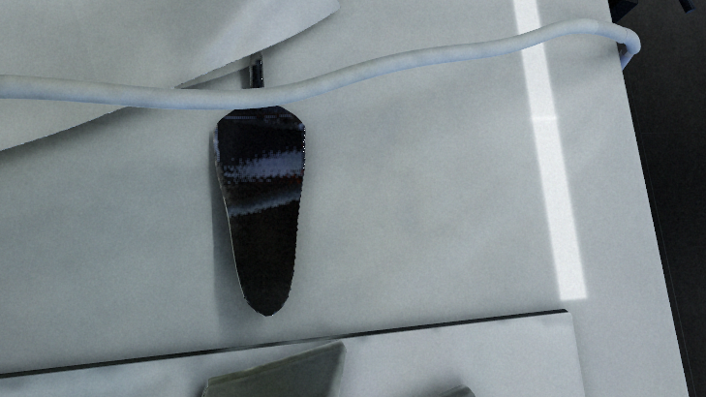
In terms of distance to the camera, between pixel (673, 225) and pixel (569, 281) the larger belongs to pixel (673, 225).
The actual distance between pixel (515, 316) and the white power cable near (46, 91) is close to 23 cm.
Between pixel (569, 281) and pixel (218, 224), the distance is 19 cm.
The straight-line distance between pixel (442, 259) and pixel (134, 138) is 17 cm.
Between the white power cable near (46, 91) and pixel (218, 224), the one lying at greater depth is pixel (218, 224).
